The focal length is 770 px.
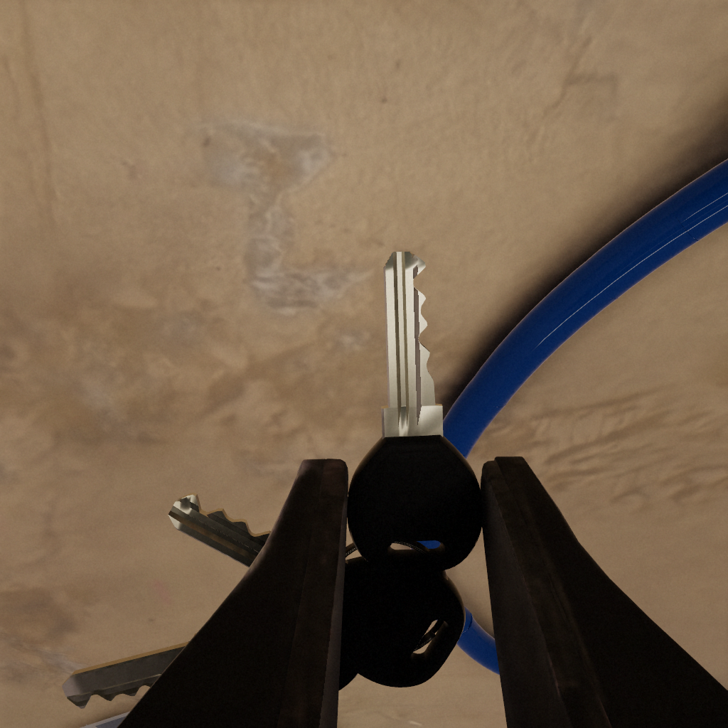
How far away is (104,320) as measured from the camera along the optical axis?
21.7 centimetres

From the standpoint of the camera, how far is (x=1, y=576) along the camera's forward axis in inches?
12.09

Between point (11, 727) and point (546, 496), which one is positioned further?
point (11, 727)

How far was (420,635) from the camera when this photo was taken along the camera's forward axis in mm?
133

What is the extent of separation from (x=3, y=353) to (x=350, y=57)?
13.6 centimetres

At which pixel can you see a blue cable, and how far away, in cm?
(582, 292), 19.0 cm

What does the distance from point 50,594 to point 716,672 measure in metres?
0.297

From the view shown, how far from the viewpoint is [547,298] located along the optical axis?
198 mm

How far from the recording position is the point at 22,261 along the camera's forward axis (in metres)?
0.204

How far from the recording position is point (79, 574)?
305 mm

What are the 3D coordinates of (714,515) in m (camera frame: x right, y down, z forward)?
(0.125, 0.054, 0.272)

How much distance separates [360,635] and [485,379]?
0.325ft

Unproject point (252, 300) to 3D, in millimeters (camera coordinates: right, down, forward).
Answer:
(-31, -18, 212)

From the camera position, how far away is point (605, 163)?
18.2 centimetres

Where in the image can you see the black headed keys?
(384,589)

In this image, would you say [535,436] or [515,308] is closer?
[515,308]

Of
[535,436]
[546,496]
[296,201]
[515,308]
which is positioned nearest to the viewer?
[546,496]

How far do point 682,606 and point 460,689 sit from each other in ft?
0.374

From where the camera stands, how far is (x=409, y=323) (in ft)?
0.410
